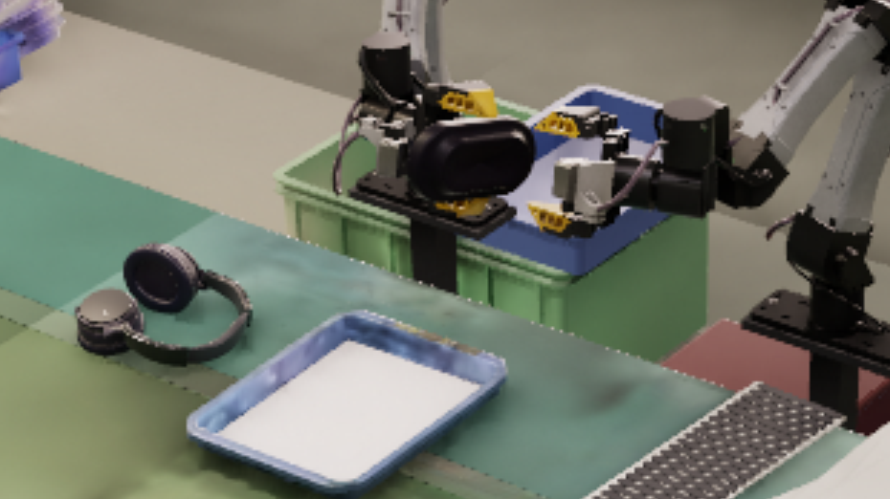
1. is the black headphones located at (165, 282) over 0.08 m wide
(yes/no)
Yes
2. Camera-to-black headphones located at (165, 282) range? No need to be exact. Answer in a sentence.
The camera is 3.9 m from the black headphones located at (165, 282).
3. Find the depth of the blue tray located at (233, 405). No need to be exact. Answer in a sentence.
The camera is 3.7 m from the blue tray located at (233, 405).
